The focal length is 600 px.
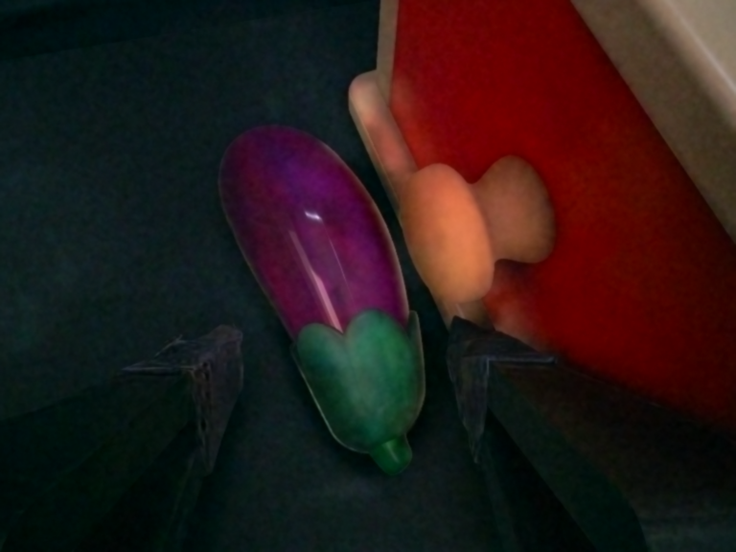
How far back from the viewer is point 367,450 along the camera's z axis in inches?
4.97

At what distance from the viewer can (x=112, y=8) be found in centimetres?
19.5

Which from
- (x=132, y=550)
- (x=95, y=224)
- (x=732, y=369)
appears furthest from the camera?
(x=95, y=224)

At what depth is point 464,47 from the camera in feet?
0.353

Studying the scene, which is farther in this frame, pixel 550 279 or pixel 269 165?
pixel 269 165

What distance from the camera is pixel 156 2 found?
0.644 ft

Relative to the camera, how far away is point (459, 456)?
142 mm

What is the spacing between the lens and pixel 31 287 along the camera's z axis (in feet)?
0.510

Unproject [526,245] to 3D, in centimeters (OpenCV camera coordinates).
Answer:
(2.6, -0.5, 9.9)

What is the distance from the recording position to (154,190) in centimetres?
16.8

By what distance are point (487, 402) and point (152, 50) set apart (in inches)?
5.89

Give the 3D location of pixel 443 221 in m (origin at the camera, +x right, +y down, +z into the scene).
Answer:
(0.011, -0.008, 0.091)

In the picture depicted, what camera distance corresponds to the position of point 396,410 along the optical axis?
121 millimetres

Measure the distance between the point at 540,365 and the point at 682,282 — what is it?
3.4 centimetres

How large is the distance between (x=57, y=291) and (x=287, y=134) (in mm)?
74

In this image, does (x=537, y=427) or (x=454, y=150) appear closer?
(x=537, y=427)

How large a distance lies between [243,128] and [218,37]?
0.035 m
